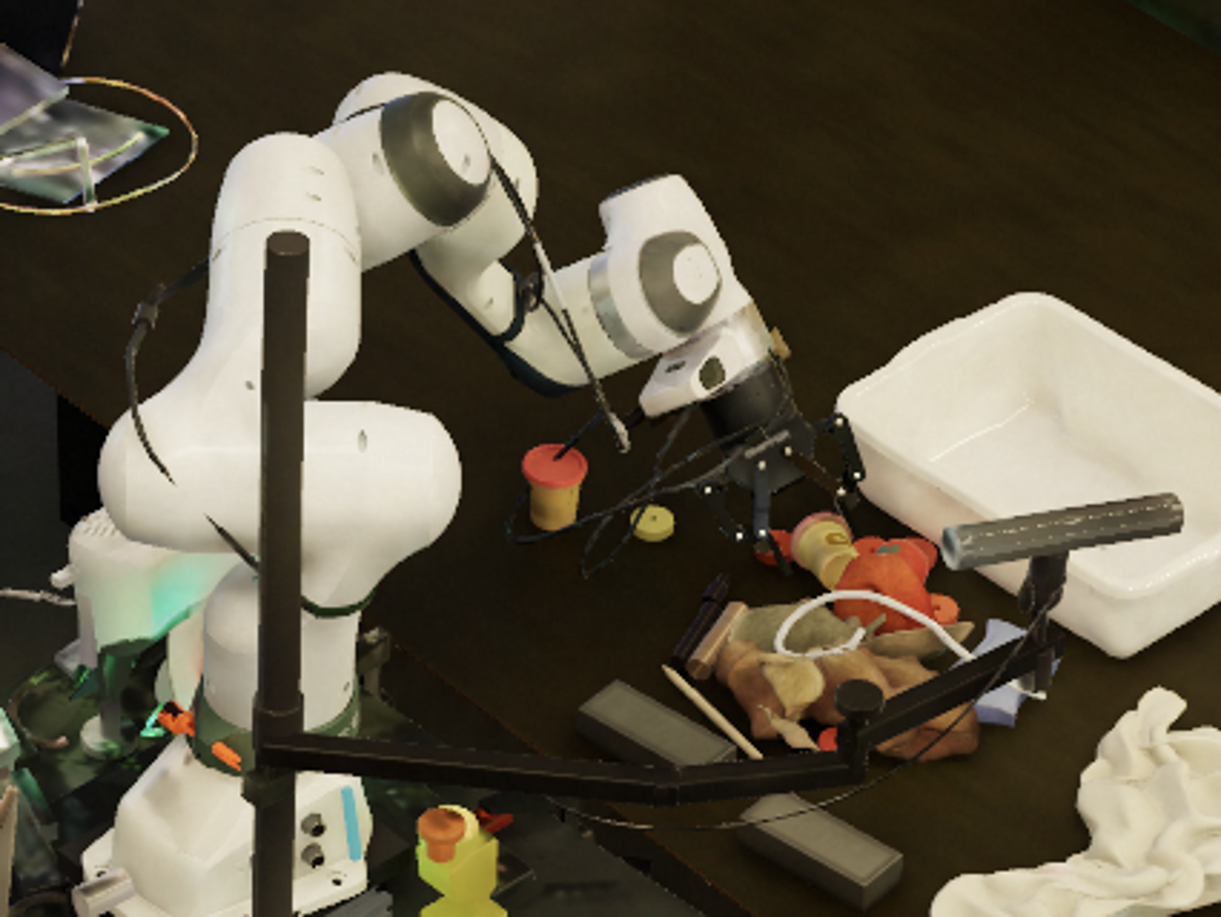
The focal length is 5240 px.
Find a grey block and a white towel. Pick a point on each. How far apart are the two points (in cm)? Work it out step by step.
Grey block: pixel (861, 886), depth ≈ 411.0 cm
White towel: pixel (1219, 815), depth ≈ 418.4 cm
Offset across the image ≈ 29.2 cm
Depth offset = 418.4 - 411.0 = 7.4 cm
Total distance = sqrt(offset across the image^2 + depth offset^2) = sqrt(29.2^2 + 7.4^2) = 30.1 cm
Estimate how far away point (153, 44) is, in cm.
506.7
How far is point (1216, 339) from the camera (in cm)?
477.3
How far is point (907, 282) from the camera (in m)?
4.818
